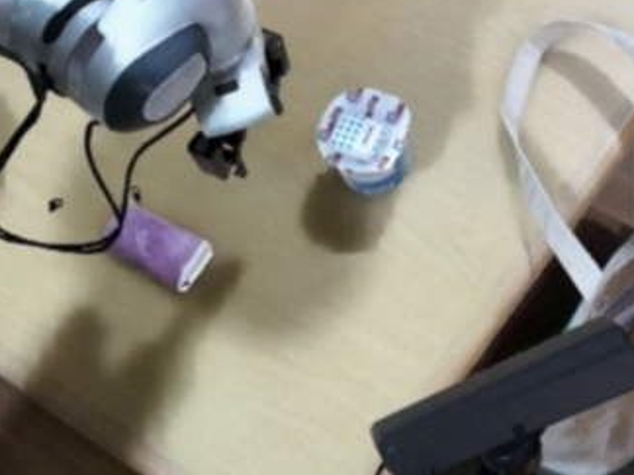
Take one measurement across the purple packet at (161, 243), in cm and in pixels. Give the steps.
Real size ≈ 5.8 cm
Opposite edges: (146, 273), (171, 224)
Size in the image = √((171 − 146)² + (273 − 224)²) = 55 px
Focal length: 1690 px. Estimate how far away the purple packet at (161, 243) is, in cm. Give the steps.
Distance from the camera = focal length × real size ÷ size in the image = 1690 × 5.8 ÷ 55 = 178.2 cm
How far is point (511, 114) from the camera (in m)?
1.790
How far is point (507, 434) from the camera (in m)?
1.079
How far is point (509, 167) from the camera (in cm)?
178.1
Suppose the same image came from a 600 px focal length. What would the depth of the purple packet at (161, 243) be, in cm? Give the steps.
Distance from the camera = focal length × real size ÷ size in the image = 600 × 5.8 ÷ 55 = 63.3 cm
